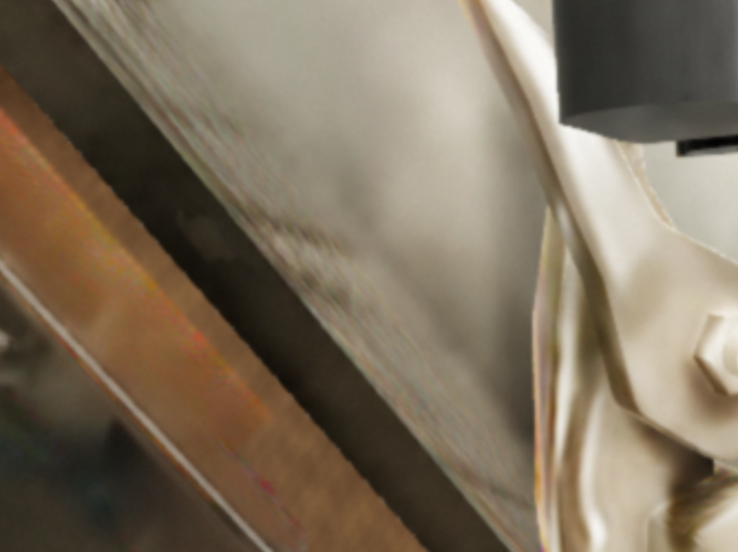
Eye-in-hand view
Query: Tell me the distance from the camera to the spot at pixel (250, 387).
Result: ~71.8 centimeters
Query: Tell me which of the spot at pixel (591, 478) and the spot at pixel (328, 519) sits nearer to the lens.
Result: the spot at pixel (591, 478)
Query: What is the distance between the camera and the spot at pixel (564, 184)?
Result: ~9.6 centimeters
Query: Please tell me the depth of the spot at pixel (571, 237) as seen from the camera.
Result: ~9.9 centimeters
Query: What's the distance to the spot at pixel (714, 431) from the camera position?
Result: ~9.9 centimeters
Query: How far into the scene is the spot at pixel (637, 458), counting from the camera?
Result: ~10.6 centimeters
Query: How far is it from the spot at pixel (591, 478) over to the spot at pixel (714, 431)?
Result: ~1.8 centimeters
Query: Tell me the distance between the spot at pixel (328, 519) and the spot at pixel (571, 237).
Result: ~66.6 centimeters
